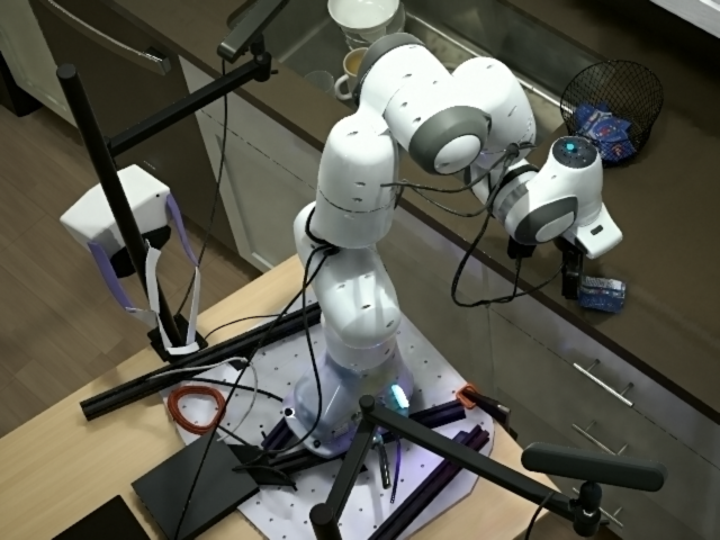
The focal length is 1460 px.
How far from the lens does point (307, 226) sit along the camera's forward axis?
210.0 cm

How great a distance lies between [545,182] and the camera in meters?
2.228

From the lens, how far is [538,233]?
224.2cm

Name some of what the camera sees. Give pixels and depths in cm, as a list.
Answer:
- headset (142, 199): 239.7 cm
- black basket (647, 131): 261.4 cm
- blue sachet (604, 291): 251.8 cm

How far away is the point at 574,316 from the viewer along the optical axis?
2521mm

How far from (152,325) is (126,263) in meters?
0.113

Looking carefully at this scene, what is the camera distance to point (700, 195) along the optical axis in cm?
262.2

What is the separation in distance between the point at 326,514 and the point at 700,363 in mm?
837

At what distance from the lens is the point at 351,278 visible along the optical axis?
2.091 m

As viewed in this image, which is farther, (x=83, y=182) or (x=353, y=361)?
(x=83, y=182)

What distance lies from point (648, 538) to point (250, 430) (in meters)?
0.991

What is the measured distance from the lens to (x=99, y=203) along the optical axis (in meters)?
2.390

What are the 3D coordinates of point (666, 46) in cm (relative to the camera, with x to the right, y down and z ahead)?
(59.2, -43.1, 282.7)

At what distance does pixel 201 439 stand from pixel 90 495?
20.8 centimetres

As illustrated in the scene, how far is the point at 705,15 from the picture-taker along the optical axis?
2.229m

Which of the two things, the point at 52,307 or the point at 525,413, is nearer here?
the point at 525,413

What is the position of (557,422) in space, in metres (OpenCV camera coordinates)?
(0.394, 0.305, 2.924)

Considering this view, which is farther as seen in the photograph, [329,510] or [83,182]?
[83,182]
